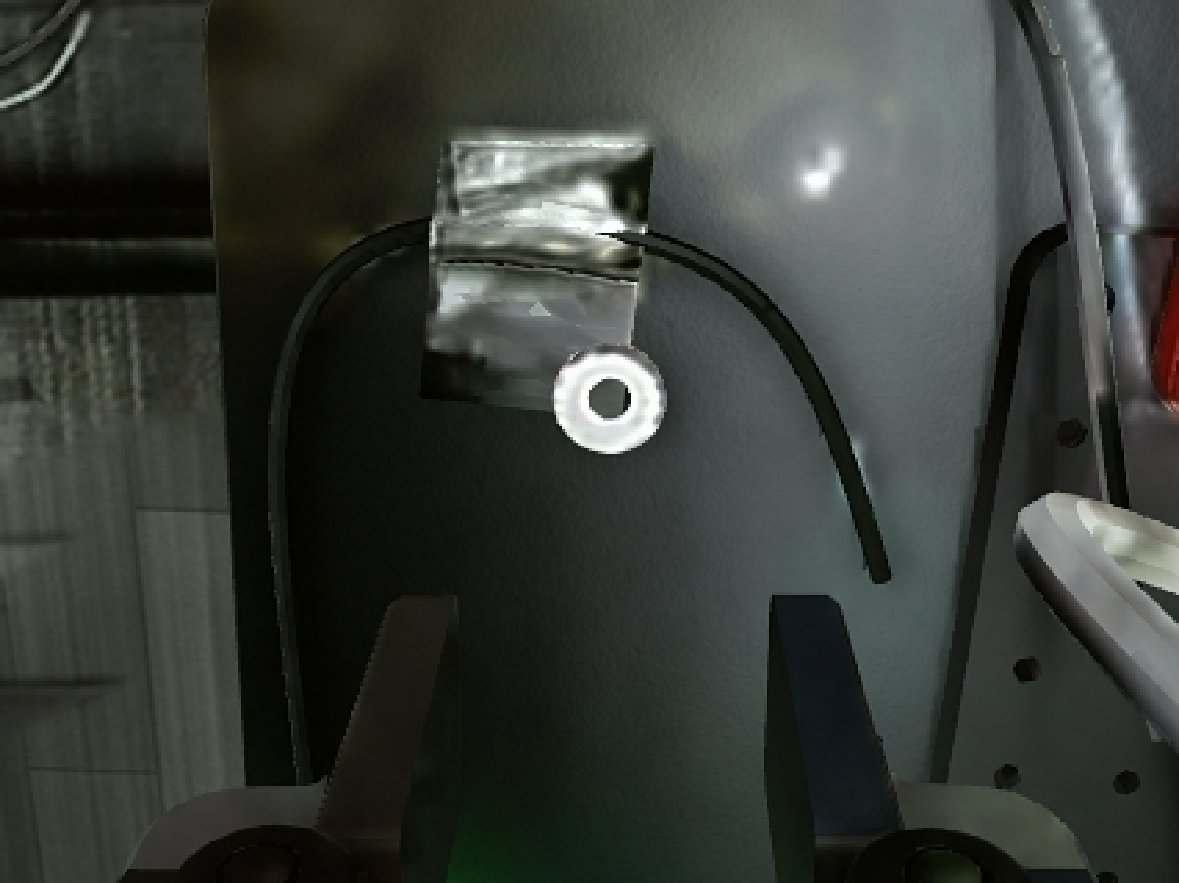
How wide is the washer @ (629, 424) from the gripper's point of view (inches)? Tell me briefly.
=> The breadth of the washer @ (629, 424) is about 0.9 inches.
camera to the washer @ (629, 424) distance pls
Answer in inches. Tell me briefly.
=> Relative to the camera, the washer @ (629, 424) sits at a depth of 10.3 inches.
